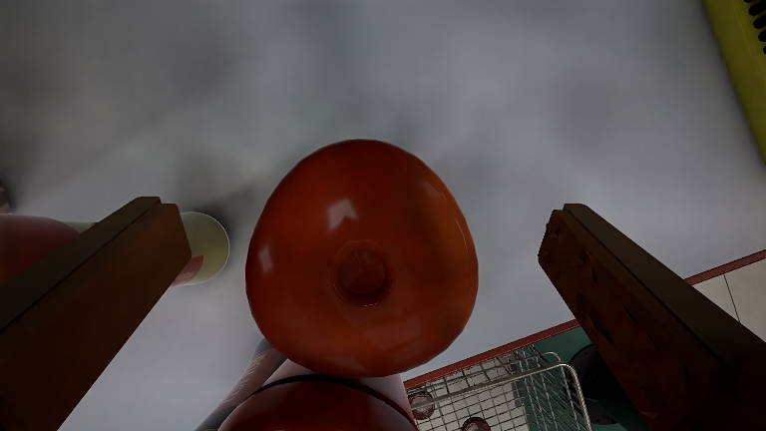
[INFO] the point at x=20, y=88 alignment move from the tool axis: 18.6 centimeters left and 0.5 centimeters up
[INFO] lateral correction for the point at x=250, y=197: left
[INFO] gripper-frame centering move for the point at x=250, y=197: 6.6 centimeters left and 4.8 centimeters down
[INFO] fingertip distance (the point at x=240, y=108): 15.3 centimeters
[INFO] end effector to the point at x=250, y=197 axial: 11.2 centimeters
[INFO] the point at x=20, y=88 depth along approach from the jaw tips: 13.8 centimeters
